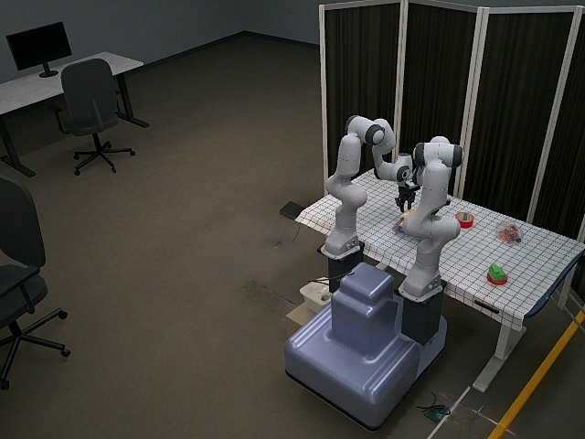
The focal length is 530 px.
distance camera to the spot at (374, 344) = 2.71m
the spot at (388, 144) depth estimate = 2.68m
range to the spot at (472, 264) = 2.74m
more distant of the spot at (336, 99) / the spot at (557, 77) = The spot at (336, 99)
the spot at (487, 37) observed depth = 3.05m
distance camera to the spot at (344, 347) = 2.79m
